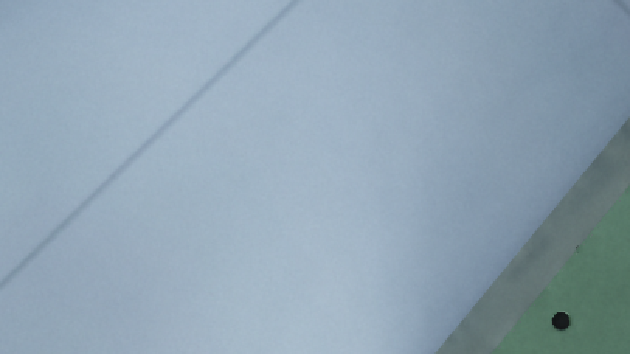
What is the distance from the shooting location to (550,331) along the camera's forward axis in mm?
829

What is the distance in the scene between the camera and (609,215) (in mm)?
836

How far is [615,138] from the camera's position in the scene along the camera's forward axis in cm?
108.3

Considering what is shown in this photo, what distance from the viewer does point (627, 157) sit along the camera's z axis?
938 mm

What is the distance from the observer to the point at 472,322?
1023 mm

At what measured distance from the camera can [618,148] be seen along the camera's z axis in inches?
40.19

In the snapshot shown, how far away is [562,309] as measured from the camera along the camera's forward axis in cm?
83.1

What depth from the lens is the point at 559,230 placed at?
971mm

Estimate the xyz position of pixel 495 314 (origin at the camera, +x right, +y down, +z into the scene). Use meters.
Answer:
(0.129, 0.098, 0.941)

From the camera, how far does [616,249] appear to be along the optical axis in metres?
0.834
